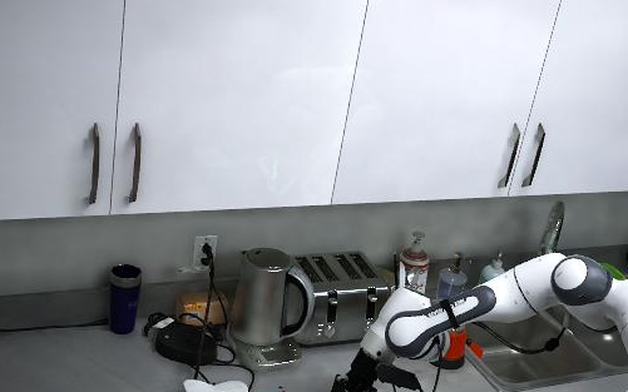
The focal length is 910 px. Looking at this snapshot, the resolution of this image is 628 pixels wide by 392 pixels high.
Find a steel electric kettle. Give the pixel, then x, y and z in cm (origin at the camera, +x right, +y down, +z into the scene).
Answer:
[267,276], at (-11.8, 20.4, 231.5)

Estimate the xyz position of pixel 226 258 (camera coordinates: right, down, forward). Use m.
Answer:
(-0.242, 0.173, 2.519)

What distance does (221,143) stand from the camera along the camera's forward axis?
1963mm

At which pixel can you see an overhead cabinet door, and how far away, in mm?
(435, 120), 2168 mm

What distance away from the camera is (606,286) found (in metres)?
1.75

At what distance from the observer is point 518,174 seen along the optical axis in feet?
7.73

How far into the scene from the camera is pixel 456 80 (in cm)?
214.2

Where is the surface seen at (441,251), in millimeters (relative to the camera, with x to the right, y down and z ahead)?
(400, 173, 2837)

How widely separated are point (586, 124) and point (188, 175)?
1076 millimetres

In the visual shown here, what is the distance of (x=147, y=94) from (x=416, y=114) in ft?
2.12

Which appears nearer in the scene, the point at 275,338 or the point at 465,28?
the point at 465,28

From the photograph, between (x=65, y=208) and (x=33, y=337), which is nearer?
(x=65, y=208)

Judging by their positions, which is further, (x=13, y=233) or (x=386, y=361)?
(x=13, y=233)

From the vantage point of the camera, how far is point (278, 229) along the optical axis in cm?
254.8

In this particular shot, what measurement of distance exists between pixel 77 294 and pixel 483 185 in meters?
1.08

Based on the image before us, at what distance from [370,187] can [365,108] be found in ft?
0.68

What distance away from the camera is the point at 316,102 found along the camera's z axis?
6.606 feet

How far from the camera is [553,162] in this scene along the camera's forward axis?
2388 mm

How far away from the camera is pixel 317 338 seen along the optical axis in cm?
244.1
